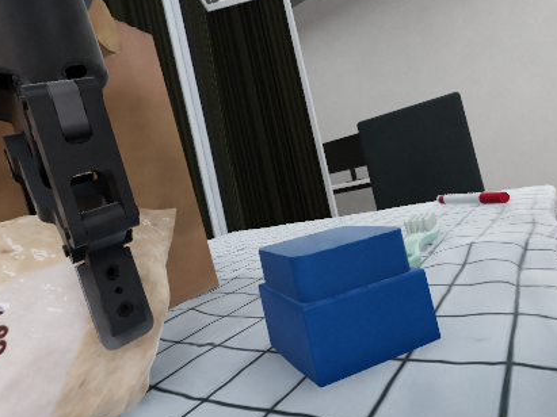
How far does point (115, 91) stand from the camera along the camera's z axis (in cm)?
33.4

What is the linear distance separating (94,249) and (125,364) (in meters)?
0.061

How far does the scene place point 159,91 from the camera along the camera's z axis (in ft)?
1.276

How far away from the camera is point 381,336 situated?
0.557ft

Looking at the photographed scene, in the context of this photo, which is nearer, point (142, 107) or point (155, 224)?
point (155, 224)

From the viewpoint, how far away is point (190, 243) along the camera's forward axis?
0.384 metres

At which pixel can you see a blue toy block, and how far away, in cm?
(353, 289), 16.8 cm

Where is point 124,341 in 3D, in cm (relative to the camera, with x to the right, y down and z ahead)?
(-6.4, 5.5, 15.7)

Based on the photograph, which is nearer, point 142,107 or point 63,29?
point 63,29

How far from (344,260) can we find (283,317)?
0.137ft

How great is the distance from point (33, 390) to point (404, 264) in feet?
0.530

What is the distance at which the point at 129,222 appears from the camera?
13.9 centimetres

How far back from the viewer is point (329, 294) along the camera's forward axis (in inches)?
6.47

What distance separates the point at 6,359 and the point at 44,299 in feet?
0.079

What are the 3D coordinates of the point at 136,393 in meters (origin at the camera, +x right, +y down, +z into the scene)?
(-0.067, 0.086, 0.182)

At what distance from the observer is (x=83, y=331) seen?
156 mm

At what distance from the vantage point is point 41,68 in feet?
0.481

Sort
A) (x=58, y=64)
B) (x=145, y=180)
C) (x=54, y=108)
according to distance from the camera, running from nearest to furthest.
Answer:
(x=54, y=108) < (x=58, y=64) < (x=145, y=180)
